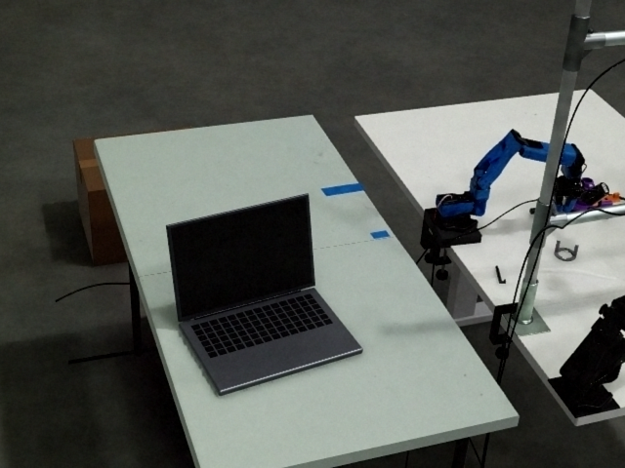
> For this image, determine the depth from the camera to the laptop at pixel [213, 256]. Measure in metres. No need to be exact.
2.1 m
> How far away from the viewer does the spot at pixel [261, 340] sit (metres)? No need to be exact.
2.1 m
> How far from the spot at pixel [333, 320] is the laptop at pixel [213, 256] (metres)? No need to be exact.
0.3 m
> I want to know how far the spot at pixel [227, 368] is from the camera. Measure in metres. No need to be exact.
2.0 m
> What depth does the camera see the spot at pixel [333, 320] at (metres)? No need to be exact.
2.1 m
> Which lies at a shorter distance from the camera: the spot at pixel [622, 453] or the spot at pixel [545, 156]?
the spot at pixel [545, 156]
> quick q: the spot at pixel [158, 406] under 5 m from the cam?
yes
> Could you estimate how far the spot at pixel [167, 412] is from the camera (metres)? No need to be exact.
3.0 m
